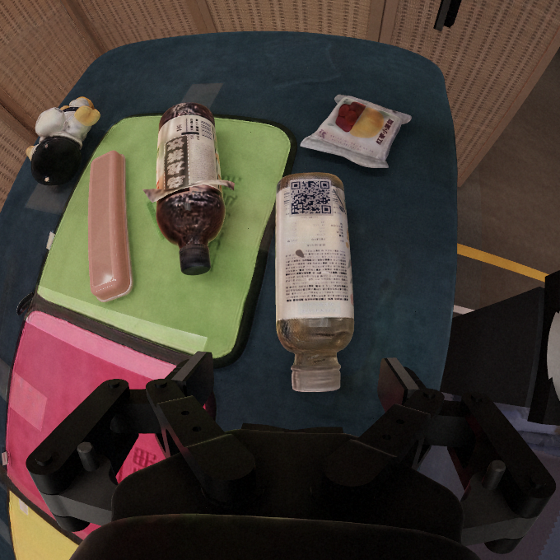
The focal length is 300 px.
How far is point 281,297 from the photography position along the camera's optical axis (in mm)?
224

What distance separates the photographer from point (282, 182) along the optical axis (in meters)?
0.25

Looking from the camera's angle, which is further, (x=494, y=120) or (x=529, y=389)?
(x=494, y=120)

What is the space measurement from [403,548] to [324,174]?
253mm

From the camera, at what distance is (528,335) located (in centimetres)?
25.9

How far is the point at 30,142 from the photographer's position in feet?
1.93

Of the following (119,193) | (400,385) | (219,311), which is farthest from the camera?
(119,193)

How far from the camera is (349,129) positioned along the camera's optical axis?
29.2cm

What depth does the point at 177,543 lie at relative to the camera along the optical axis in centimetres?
2.1

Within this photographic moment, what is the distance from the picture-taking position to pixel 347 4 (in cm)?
49.6

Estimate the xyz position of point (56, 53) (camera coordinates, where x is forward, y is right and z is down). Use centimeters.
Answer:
(57.7, -73.7, -73.9)

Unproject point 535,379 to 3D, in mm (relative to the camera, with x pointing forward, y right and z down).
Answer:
(231, 282, 110)

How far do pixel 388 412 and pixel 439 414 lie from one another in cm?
2.9

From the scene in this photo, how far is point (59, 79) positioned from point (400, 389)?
117.2cm

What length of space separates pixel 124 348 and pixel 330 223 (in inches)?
9.24

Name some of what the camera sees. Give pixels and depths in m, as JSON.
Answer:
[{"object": "long pink block", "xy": [106, 208], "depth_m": 0.290}, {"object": "pale yellow drink bottle", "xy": [313, 268], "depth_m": 0.220}, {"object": "yellow cloth", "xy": [77, 543], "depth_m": 0.211}, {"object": "dark brown tea bottle", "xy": [178, 209], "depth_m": 0.238}, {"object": "white snack packet", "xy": [366, 133], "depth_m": 0.289}]

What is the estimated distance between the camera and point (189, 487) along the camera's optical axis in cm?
5.5

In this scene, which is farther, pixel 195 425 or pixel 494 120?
pixel 494 120
